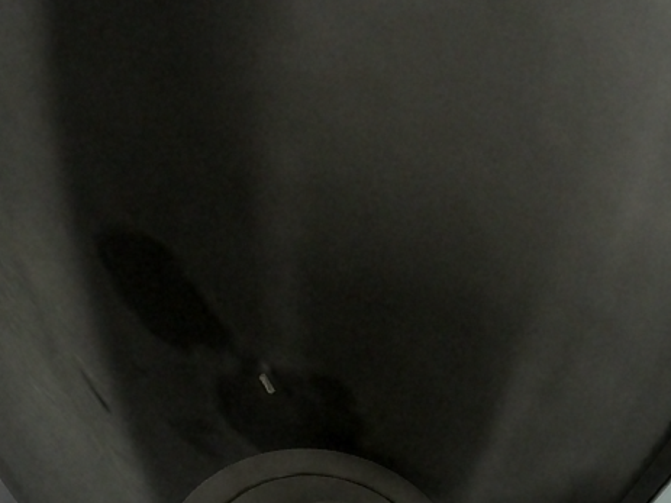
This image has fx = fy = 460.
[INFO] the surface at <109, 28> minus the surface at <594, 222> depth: 2.7 centimeters
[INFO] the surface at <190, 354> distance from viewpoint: 14.1 centimeters
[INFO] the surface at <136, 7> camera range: 9.5 centimeters
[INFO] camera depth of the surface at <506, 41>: 6.9 centimeters
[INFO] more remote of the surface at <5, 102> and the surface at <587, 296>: the surface at <5, 102>
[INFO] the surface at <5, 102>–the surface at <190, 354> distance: 11.6 centimeters
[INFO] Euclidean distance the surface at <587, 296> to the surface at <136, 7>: 11.9 centimeters
